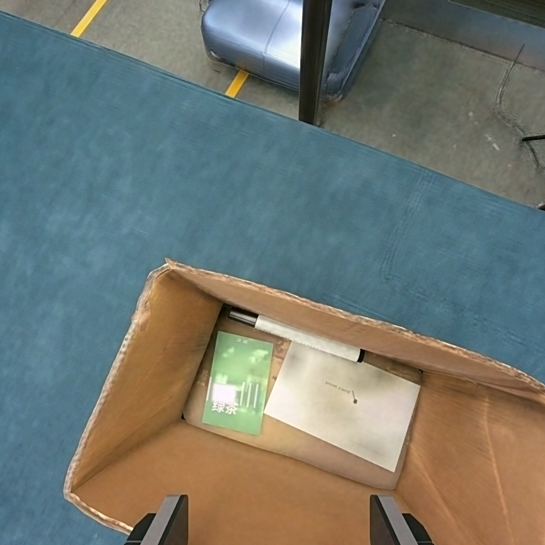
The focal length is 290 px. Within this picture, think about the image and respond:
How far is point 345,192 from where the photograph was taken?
346 millimetres

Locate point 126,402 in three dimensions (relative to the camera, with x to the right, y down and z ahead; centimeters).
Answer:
(-9.1, 8.1, 18.3)

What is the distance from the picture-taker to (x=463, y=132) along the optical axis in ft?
3.844

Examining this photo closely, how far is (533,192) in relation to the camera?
3.628ft

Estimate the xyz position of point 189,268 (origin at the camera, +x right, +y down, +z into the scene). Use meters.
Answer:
(-0.049, -0.002, 0.174)

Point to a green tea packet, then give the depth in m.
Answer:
(227, 395), 0.296 m

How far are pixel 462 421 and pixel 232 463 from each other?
0.600 ft

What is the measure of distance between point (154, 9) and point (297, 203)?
1.642 m

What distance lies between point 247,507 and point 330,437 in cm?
12.3

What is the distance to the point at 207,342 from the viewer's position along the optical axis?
308 mm

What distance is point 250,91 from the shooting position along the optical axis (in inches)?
49.65

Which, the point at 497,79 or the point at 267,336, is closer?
the point at 267,336

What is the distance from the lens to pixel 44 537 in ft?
0.950

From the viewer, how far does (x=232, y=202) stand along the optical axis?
1.151ft

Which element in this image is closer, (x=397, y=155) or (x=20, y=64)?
(x=20, y=64)

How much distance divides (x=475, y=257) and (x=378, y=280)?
0.113 meters

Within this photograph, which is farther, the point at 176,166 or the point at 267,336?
the point at 176,166

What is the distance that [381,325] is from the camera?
0.161 meters
